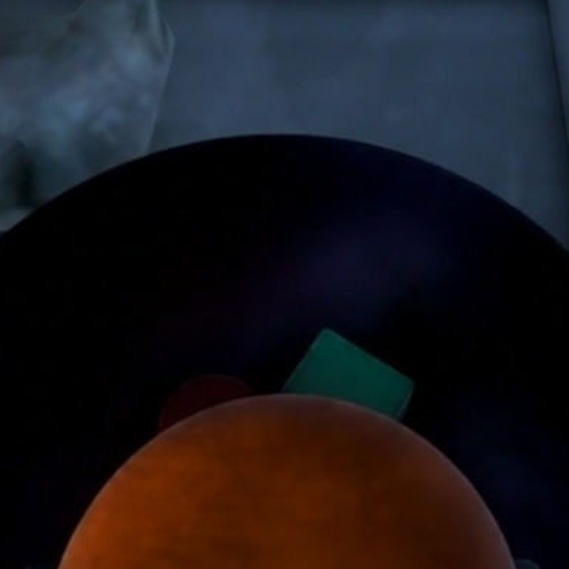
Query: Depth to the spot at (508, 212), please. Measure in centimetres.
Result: Approximately 20 centimetres.
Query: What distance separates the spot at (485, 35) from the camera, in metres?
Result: Approximately 0.30 metres.
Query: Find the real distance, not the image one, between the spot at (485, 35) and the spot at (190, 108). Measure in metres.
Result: Approximately 0.11 metres.
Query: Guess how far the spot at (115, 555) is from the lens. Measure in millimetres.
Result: Approximately 117 millimetres.
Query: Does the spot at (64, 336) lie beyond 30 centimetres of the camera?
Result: No.
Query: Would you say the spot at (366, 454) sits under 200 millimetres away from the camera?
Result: Yes.
